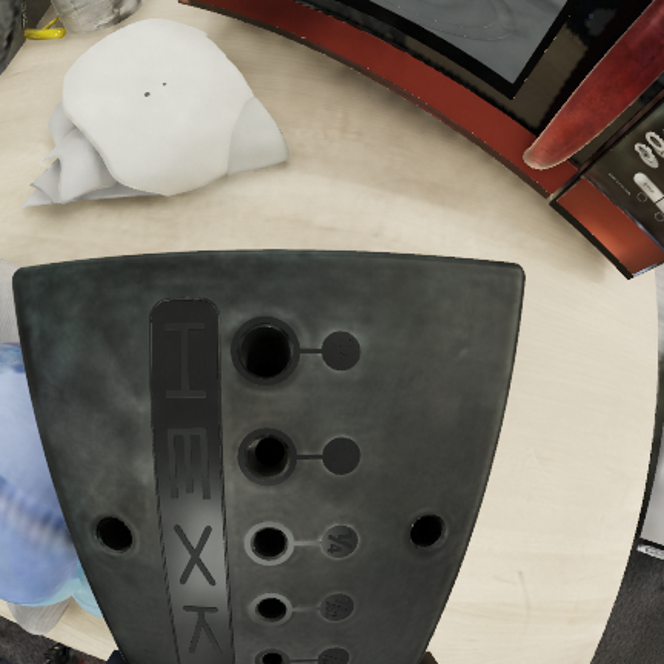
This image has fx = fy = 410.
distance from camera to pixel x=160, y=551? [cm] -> 8.0 centimetres
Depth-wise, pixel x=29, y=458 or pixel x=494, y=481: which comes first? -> pixel x=29, y=458
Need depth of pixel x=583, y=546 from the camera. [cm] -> 27.1 centimetres
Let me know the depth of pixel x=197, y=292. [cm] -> 8.5 centimetres
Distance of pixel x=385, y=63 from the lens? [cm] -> 27.0 centimetres
